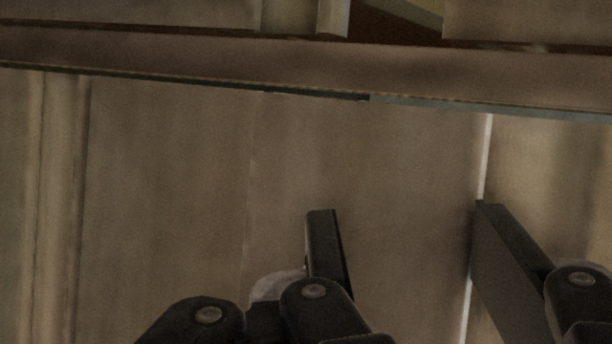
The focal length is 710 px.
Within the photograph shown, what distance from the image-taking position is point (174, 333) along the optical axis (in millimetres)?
112

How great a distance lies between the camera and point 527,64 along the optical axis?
258 mm

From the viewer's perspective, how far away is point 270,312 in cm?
12.9

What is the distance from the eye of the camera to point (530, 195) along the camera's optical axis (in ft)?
0.583

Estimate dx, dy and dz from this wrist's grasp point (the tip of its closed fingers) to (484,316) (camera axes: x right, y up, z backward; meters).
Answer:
(0.023, -0.021, -0.012)

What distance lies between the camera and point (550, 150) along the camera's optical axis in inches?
6.89

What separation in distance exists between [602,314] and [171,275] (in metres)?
0.245

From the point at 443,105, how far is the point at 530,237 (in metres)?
1.448

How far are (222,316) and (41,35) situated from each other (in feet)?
0.987

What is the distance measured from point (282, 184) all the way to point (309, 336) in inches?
3.51

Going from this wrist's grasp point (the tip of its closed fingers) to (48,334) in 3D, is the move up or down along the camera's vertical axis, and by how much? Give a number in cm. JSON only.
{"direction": "down", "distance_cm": 7.3}

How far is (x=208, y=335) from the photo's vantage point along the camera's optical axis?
11.2cm

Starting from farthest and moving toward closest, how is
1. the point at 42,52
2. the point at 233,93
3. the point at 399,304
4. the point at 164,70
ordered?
the point at 42,52 → the point at 164,70 → the point at 233,93 → the point at 399,304

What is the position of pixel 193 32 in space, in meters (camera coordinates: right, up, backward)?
(-0.118, 0.147, -0.744)

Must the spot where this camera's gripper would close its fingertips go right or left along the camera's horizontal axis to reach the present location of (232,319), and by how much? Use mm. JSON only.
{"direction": "left", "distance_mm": 36}

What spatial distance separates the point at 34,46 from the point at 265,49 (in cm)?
14.3

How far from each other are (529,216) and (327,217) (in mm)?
54

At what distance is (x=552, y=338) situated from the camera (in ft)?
0.403

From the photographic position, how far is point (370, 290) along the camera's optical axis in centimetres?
18.4

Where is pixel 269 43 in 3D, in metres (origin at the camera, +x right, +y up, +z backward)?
(-0.016, 0.056, -0.308)

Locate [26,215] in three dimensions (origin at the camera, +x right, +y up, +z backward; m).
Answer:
(-0.149, -0.023, -0.378)

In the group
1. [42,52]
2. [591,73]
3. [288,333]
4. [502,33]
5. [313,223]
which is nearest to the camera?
[288,333]

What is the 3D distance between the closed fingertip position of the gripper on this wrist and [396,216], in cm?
1.0

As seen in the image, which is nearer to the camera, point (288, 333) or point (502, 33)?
point (288, 333)

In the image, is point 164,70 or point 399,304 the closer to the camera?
point 399,304

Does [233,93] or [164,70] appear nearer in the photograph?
[233,93]

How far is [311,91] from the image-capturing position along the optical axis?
137.2cm
